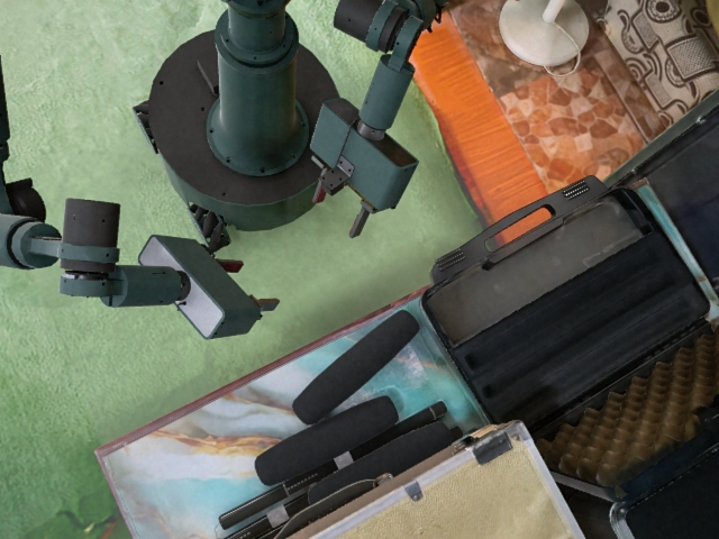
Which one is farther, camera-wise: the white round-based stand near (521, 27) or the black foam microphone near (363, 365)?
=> The white round-based stand
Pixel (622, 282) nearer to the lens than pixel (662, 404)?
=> No
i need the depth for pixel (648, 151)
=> Roughly 1.240 meters
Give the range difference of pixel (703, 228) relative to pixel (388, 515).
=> Roughly 0.435 meters
